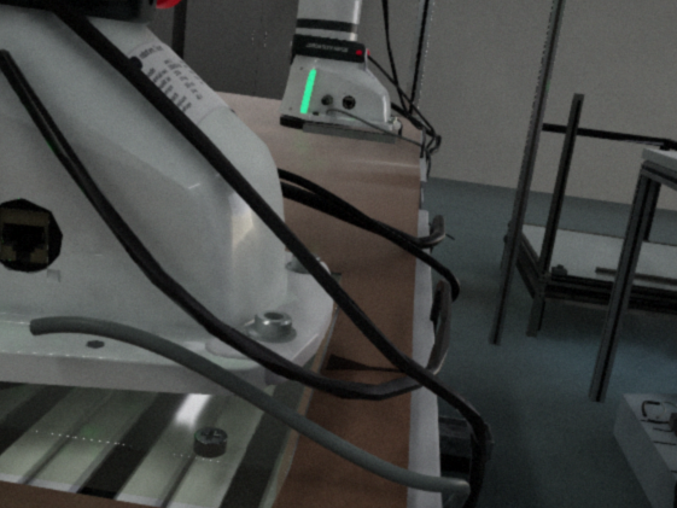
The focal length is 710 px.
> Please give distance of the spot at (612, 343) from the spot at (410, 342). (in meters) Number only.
1.889
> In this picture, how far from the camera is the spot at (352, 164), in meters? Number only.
0.882
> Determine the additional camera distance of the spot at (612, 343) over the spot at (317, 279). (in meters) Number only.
1.830
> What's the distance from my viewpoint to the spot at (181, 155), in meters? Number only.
0.224
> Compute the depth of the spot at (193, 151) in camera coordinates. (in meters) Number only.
0.228
